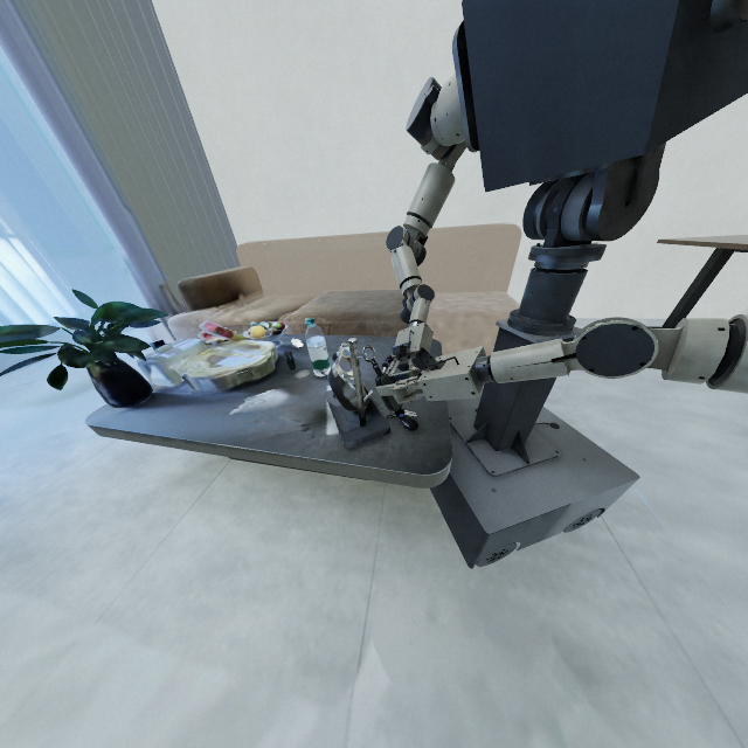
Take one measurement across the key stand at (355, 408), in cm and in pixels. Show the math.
Real size ≈ 26.2 cm
Edges: (334, 353), (368, 441)
Size in the image = √((368 - 334)² + (441 - 353)²) = 94 px
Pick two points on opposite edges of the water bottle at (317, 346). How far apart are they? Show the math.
Real size ≈ 19.5 cm
Edges: (312, 326), (324, 376)
Size in the image = √((324 - 312)² + (376 - 326)²) = 51 px
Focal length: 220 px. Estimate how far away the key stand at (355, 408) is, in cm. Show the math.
Distance = focal length · real size / size in the image = 220 · 26.2 / 94 = 61.3 cm
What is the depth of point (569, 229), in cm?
40.8
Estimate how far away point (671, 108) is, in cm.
24.1
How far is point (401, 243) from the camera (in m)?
0.686
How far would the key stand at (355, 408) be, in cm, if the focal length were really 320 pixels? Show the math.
Distance = focal length · real size / size in the image = 320 · 26.2 / 94 = 89.2 cm
